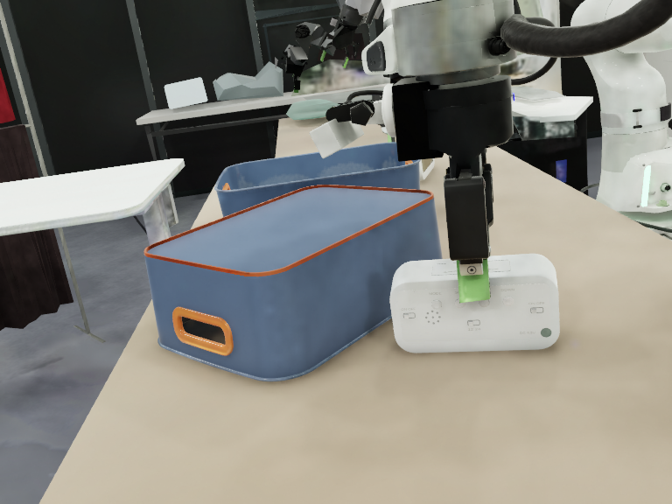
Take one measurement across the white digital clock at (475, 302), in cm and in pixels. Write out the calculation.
Actual size ≈ 13.4 cm
Opposite edges: (390, 306), (559, 300)
Apparent size = √((559 - 390)² + (306 - 300)²) = 169 px
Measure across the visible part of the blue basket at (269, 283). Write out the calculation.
Actual size ≈ 29.6 cm
Opposite edges: (158, 335), (438, 231)
Apparent size = √((438 - 158)² + (335 - 231)²) = 299 px
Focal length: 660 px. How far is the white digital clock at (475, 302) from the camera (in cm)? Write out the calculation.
Distance from the camera = focal length × actual size / apparent size = 660 × 13.4 / 169 = 52.3 cm
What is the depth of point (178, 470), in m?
0.450
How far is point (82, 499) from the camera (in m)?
0.434
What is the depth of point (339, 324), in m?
0.581
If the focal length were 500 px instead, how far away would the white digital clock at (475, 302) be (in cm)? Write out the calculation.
Distance from the camera = focal length × actual size / apparent size = 500 × 13.4 / 169 = 39.6 cm
